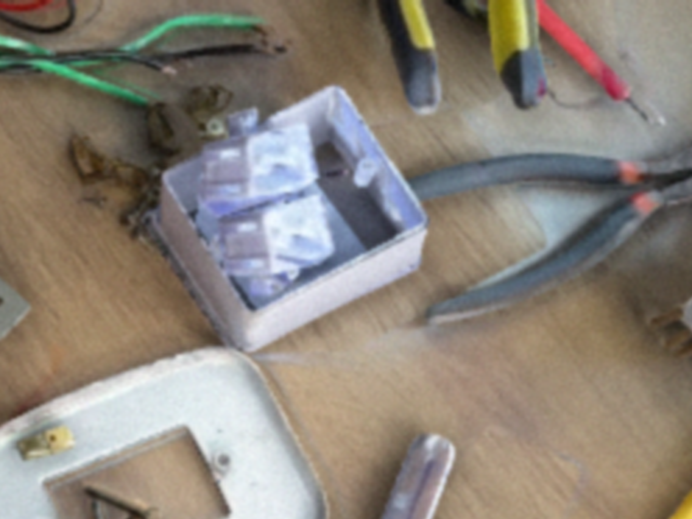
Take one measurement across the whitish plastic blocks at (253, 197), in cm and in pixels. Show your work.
Physical span ≈ 4.1 cm
Edge pixels: (203, 208), (306, 186)
Span in pixels = √((306 − 203)² + (208 − 186)²) = 105 px
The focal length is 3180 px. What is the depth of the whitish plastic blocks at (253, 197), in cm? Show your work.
Distance from the camera = focal length × physical span / span in pixels = 3180 × 4.1 / 105 = 124.2 cm
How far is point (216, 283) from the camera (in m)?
1.185
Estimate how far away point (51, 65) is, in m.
1.237
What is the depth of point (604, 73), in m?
1.261
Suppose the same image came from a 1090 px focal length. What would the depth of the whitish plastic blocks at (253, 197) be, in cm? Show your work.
Distance from the camera = focal length × physical span / span in pixels = 1090 × 4.1 / 105 = 42.6 cm
